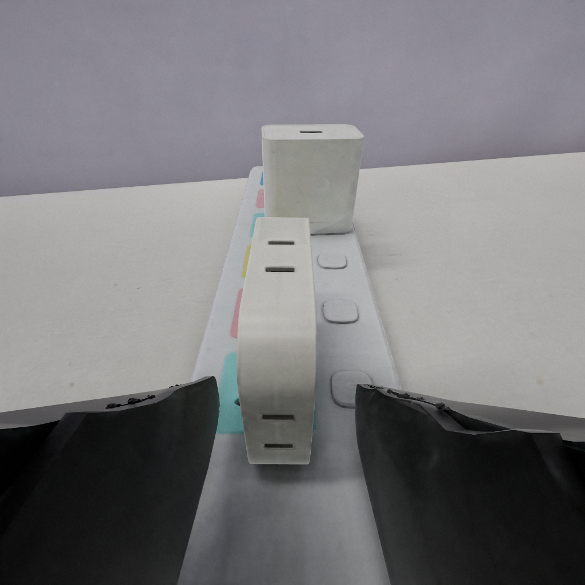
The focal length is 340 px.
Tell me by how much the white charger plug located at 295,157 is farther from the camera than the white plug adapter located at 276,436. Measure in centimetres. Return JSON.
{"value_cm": 9.9}
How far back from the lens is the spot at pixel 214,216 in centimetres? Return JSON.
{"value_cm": 29.8}
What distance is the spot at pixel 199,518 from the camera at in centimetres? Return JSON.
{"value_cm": 9.1}
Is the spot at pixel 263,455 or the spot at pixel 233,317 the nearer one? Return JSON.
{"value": "spot at pixel 263,455"}
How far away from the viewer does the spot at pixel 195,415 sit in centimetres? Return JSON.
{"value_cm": 7.5}
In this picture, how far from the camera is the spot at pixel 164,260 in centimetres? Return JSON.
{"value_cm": 24.3}
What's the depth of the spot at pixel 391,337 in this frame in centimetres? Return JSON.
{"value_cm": 18.6}
